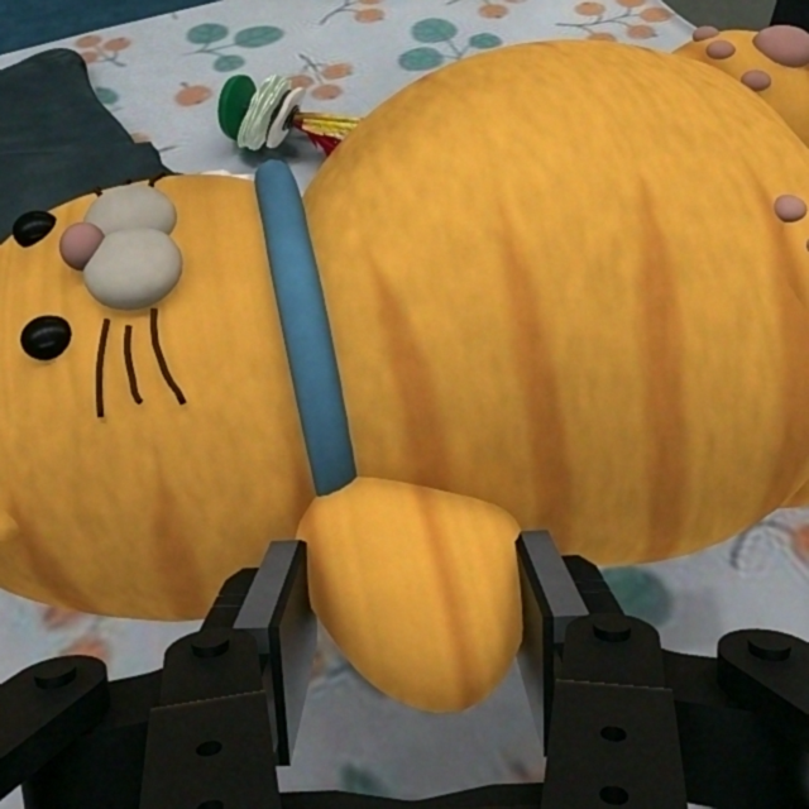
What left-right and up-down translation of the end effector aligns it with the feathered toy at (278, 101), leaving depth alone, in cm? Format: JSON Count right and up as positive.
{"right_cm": -7.4, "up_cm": 13.4}
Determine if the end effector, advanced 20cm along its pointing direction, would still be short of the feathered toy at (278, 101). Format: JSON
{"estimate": true}
